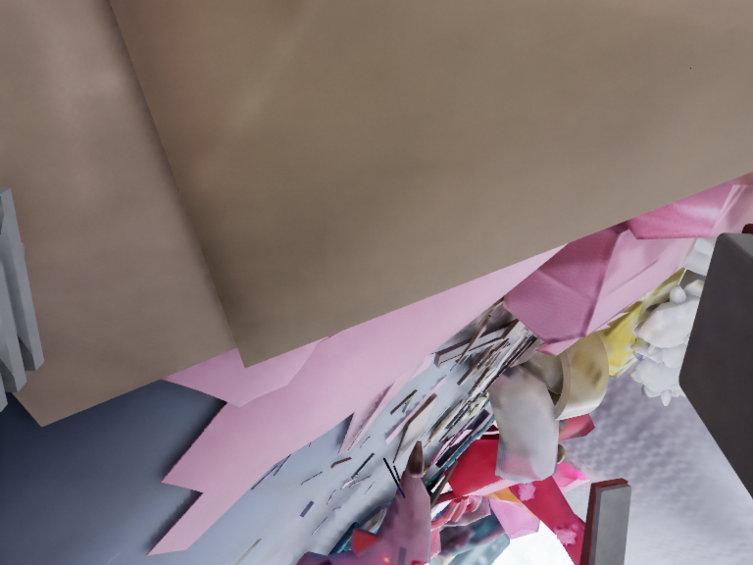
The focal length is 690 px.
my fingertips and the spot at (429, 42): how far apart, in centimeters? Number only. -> 5.8
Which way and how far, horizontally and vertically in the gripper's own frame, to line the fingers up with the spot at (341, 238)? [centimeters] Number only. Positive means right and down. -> (-0.8, 2.5)
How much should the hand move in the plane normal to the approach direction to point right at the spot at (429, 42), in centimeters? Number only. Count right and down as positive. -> (0.9, -1.9)
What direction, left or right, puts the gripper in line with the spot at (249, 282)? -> left
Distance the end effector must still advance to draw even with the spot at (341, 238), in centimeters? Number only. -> 7.6
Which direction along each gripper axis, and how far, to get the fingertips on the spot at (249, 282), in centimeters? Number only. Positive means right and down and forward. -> (-2.8, 3.3, 7.1)
